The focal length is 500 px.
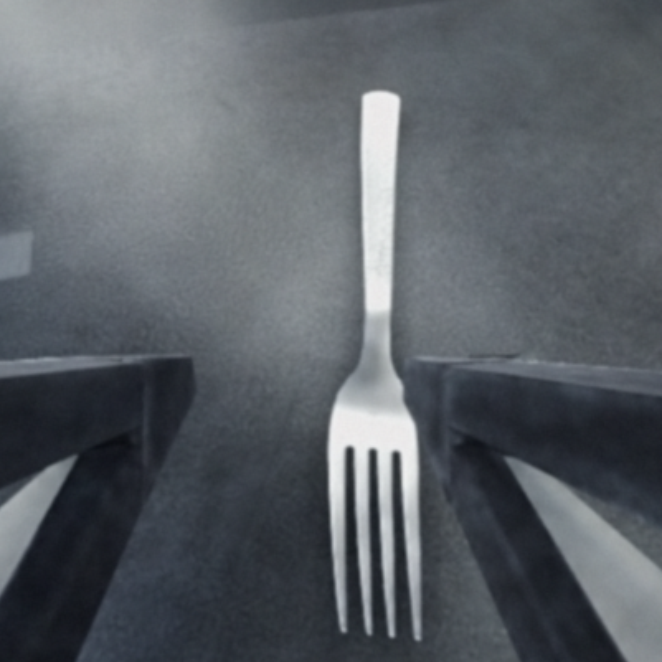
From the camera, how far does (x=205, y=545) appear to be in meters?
0.146

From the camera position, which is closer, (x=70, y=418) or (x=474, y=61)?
(x=70, y=418)

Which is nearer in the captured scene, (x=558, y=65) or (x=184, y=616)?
(x=184, y=616)

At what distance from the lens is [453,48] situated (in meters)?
0.221

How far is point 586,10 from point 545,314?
176 millimetres

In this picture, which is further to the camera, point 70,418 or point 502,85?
point 502,85

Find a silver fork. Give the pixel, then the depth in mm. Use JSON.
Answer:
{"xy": [380, 415], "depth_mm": 157}

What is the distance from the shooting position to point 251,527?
148 millimetres

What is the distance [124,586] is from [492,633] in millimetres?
97

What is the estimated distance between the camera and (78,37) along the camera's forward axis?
213 millimetres

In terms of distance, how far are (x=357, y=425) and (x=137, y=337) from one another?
0.077m

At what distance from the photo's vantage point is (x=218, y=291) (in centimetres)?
17.2

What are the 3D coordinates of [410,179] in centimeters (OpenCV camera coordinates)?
(3.1, -6.2, 19.3)

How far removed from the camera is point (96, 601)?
0.226 ft

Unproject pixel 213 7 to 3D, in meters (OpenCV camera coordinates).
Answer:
(-0.060, -0.164, 0.225)

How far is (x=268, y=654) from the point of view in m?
0.139

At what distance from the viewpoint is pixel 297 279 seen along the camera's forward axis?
0.175 m

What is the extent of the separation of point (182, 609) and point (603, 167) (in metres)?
0.213
